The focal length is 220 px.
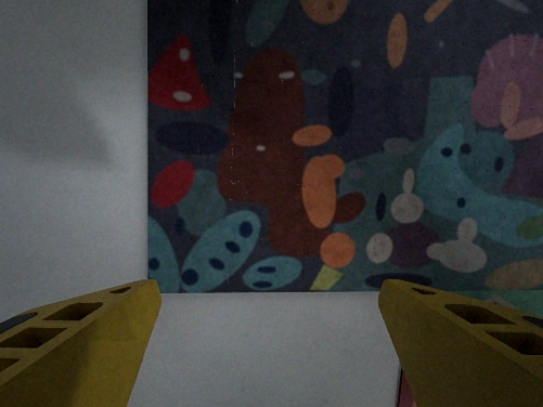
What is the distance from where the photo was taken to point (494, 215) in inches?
6.99

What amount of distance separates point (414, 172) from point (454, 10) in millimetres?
111

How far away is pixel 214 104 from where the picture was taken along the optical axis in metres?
0.138

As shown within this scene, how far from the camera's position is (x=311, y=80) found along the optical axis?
14.9cm

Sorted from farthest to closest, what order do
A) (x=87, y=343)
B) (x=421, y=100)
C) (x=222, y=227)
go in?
(x=421, y=100) > (x=222, y=227) > (x=87, y=343)

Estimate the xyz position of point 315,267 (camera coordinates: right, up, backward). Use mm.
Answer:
(29, -47, -152)

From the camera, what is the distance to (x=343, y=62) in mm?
153

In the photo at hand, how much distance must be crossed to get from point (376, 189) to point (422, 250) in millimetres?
58

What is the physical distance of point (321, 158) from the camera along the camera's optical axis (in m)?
0.151

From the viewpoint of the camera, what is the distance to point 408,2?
16.0 cm

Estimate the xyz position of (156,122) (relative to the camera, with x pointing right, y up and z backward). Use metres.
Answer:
(-0.072, 0.048, -0.131)

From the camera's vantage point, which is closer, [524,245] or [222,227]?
[222,227]

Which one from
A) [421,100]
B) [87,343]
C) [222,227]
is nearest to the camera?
[87,343]

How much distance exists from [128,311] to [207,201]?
79 millimetres

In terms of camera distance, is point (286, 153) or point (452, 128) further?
point (452, 128)

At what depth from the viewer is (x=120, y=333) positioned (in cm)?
6.4

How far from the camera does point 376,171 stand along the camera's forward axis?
0.159 meters

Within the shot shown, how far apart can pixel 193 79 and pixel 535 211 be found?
0.269 metres

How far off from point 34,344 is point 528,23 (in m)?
0.319

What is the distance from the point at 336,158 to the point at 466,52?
0.387ft

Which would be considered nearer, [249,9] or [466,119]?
[249,9]

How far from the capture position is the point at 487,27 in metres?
0.172

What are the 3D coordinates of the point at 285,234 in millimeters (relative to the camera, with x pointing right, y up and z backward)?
(8, -23, -148)
